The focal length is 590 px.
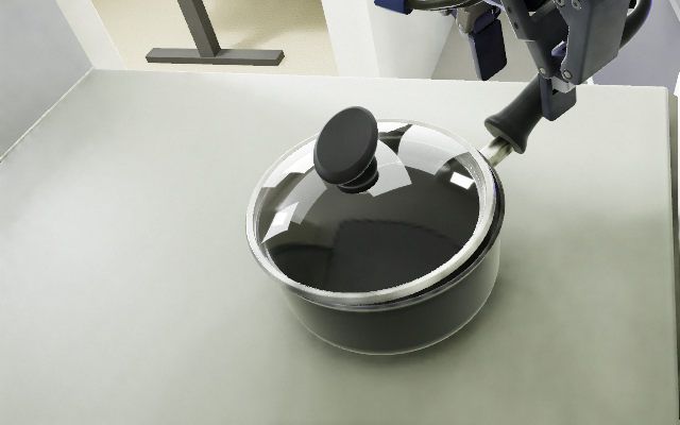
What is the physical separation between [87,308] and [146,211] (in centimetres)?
9.6

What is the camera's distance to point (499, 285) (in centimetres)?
37.6

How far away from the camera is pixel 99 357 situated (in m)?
0.400

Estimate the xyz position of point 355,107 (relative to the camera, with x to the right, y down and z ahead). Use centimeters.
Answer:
(0.9, -6.1, 34.3)

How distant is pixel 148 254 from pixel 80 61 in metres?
0.329

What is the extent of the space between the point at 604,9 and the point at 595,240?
16.8 centimetres

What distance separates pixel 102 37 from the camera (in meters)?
0.701

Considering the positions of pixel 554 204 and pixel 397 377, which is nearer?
pixel 397 377

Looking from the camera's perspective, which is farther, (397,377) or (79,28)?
(79,28)

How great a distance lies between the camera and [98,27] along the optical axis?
69.3 cm

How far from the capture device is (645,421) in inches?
11.92

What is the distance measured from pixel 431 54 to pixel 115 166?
172.1 cm

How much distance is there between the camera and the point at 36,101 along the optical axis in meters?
0.625

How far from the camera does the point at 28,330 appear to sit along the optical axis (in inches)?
16.90

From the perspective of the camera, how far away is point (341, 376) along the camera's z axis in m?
0.354

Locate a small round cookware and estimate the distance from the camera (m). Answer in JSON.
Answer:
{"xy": [403, 175], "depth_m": 0.342}

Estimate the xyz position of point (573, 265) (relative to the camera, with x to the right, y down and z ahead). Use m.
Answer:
(0.148, 0.033, 0.376)

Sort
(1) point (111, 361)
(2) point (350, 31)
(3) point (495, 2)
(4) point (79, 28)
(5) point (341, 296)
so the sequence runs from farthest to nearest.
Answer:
(2) point (350, 31)
(4) point (79, 28)
(1) point (111, 361)
(3) point (495, 2)
(5) point (341, 296)
